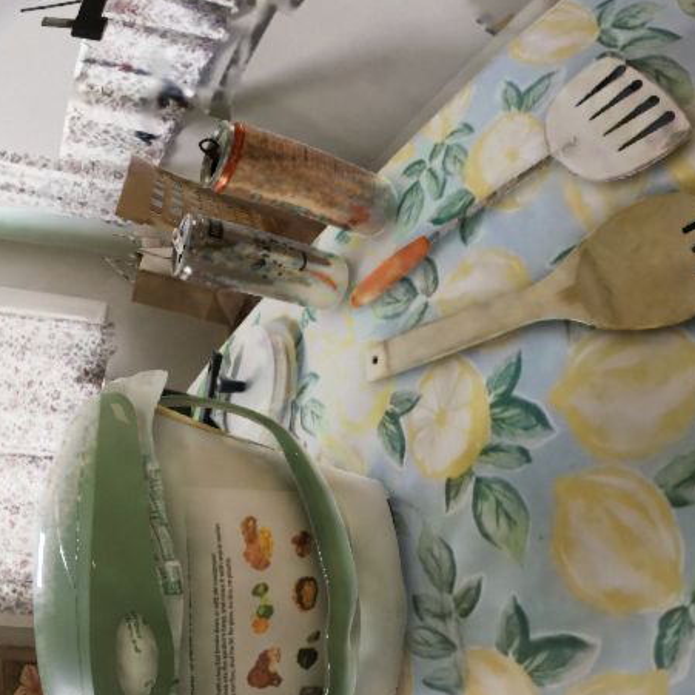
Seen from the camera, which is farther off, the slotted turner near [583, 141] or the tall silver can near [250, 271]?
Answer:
The tall silver can is farther.
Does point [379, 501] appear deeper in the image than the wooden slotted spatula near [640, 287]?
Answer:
Yes
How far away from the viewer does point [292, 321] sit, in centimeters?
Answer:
49.5 cm.
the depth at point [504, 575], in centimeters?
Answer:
The camera is 22.2 cm from point [504, 575].
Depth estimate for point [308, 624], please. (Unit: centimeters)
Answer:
Roughly 21.6 cm.
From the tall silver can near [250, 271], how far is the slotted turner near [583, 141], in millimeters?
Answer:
That's roughly 263 mm.
